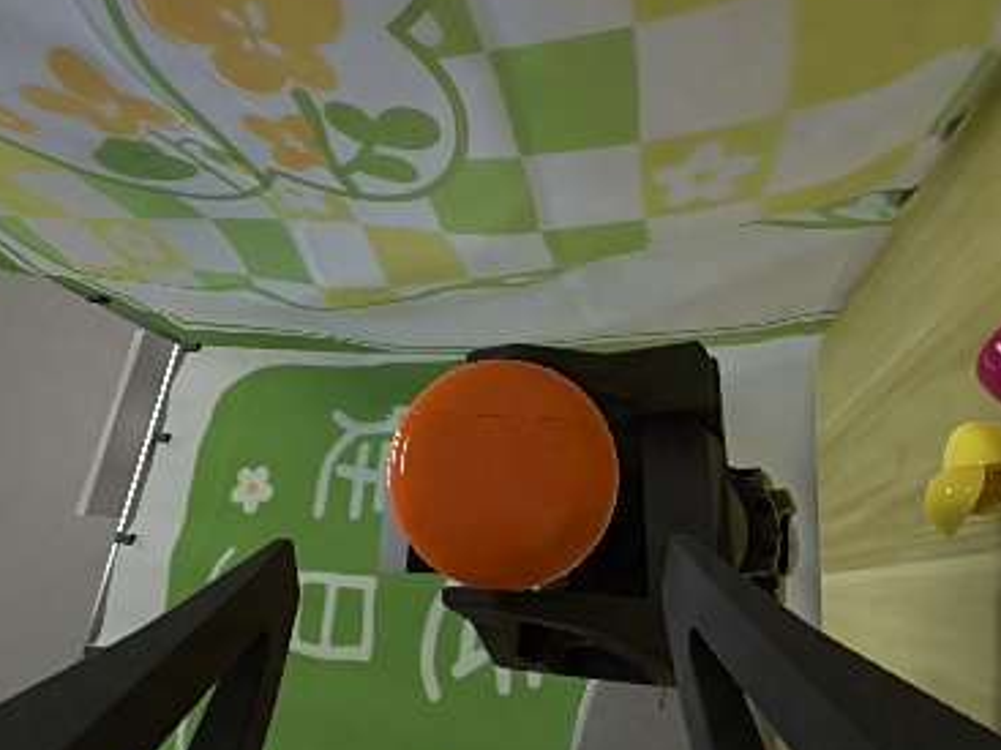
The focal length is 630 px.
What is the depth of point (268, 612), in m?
0.10
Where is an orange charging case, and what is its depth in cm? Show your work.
Location: (519, 448)
Edge pixels: (420, 393), (583, 556)
Apparent span = √((583 − 420)² + (556 − 393)²) = 231 px
True span ≈ 4.7 cm
Depth = focal length × true span ÷ apparent span = 630 × 4.7 ÷ 231 = 12.8 cm
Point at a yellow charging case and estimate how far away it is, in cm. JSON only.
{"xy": [999, 456], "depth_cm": 27.9}
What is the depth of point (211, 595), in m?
0.09
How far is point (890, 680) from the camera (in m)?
0.06
